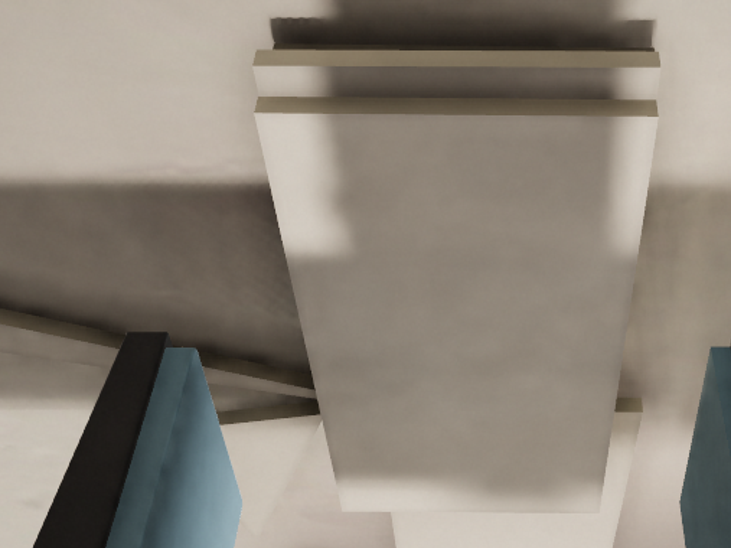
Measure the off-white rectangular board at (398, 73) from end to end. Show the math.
Physical size: about 3.6 cm
Edge pixels: (254, 73), (660, 75)
Size in pixels = sqrt((660 - 254)^2 + (75 - 73)^2) = 406 px
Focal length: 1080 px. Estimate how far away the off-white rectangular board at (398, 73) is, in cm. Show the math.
Depth = focal length * physical size / size in pixels = 1080 * 3.6 / 406 = 9.6 cm
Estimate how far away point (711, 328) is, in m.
0.14
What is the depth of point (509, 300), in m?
0.12
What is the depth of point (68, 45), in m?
0.10
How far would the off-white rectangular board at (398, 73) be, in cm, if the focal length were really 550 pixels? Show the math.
Depth = focal length * physical size / size in pixels = 550 * 3.6 / 406 = 4.9 cm
